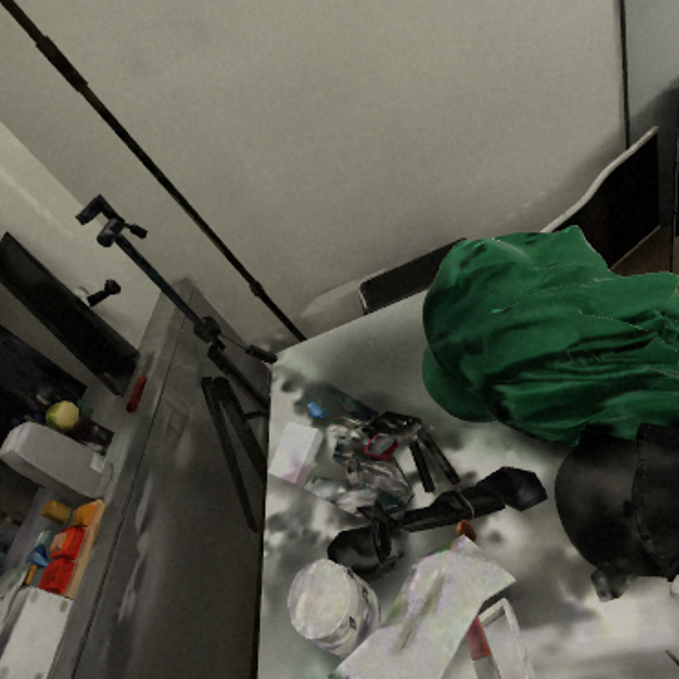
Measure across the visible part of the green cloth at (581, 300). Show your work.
Physical size ≈ 32.7 cm
Opposite edges: (580, 230), (583, 429)
Size in pixels = √((583 − 580)² + (429 − 230)²) = 199 px
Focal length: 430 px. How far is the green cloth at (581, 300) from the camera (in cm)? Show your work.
Depth = focal length × physical size ÷ size in pixels = 430 × 32.7 ÷ 199 = 70.7 cm
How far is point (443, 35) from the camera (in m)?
1.252
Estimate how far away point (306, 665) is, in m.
0.663
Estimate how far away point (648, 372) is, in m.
0.596
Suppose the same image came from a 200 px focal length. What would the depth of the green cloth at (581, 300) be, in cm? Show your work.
Depth = focal length × physical size ÷ size in pixels = 200 × 32.7 ÷ 199 = 32.9 cm
